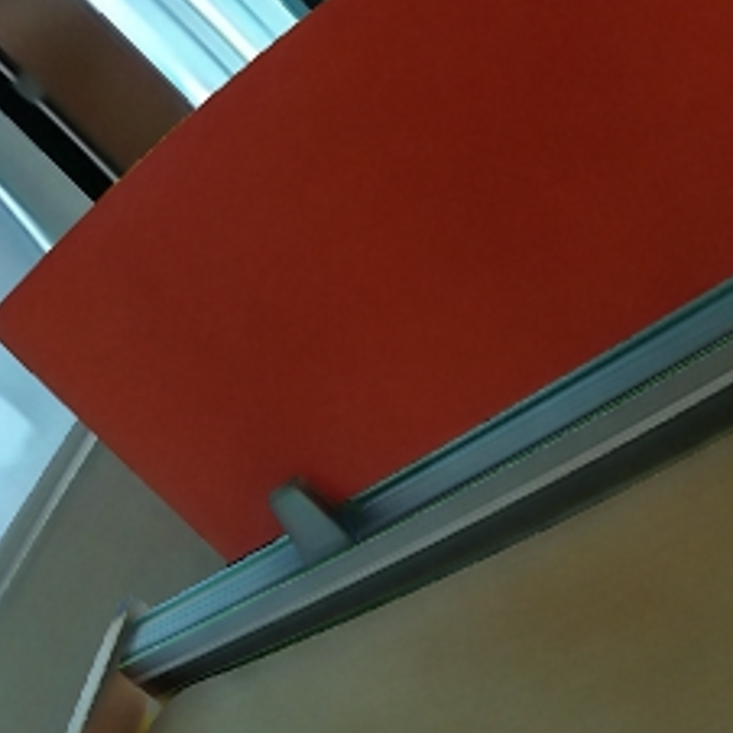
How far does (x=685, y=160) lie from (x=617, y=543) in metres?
0.260

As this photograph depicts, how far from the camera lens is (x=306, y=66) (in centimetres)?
45.5

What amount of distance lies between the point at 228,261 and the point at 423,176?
0.146 meters

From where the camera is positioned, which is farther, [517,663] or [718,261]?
[718,261]

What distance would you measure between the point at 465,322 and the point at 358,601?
25.8 centimetres

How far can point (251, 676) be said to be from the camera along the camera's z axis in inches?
24.73

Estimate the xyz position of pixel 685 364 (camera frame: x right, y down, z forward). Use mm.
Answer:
(226, -8, 506)

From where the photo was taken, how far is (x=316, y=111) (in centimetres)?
46.8

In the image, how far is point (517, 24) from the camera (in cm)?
43.5

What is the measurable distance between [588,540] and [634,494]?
47 millimetres

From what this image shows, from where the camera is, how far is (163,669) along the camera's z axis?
2.236ft

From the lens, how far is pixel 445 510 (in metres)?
0.571

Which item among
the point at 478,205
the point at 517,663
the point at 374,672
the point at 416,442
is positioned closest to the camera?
the point at 517,663

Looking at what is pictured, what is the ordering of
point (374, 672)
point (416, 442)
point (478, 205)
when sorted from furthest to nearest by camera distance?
point (416, 442)
point (374, 672)
point (478, 205)

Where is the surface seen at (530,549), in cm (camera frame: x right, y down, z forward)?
(12.3, 13.1, 53.9)

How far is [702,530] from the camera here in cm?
44.7

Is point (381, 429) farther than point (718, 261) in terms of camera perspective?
Yes

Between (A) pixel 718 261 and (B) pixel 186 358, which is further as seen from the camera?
(B) pixel 186 358

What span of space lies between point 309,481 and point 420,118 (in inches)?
11.71

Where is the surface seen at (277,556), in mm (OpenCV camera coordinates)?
(-80, 172, 664)

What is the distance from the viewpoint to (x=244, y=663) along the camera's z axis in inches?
26.31

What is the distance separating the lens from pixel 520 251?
0.505 meters

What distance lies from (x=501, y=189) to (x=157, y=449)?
33.7 cm
